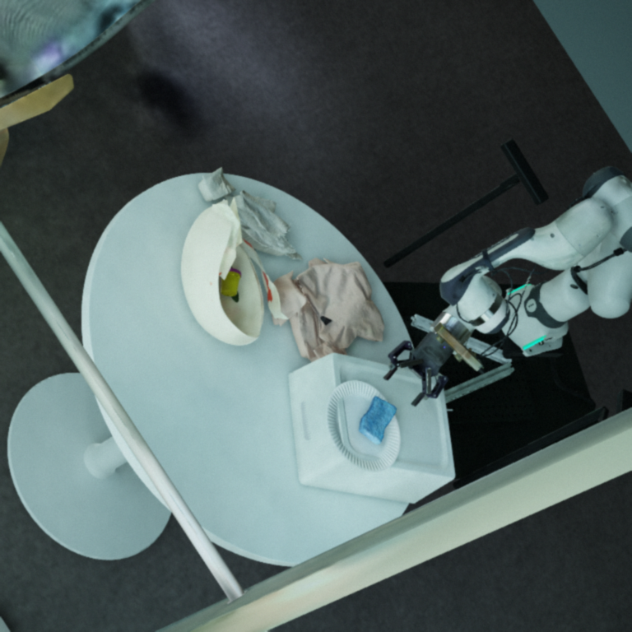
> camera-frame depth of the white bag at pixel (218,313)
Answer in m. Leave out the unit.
4.40
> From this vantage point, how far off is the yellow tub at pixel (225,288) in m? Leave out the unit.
4.53
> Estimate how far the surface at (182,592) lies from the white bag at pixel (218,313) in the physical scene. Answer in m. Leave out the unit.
1.03
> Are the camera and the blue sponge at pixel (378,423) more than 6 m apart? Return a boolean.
false
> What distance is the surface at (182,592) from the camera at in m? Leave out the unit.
5.10
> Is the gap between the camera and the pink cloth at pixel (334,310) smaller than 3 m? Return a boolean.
false
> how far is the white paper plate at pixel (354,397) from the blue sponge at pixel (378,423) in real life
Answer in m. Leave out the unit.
0.08
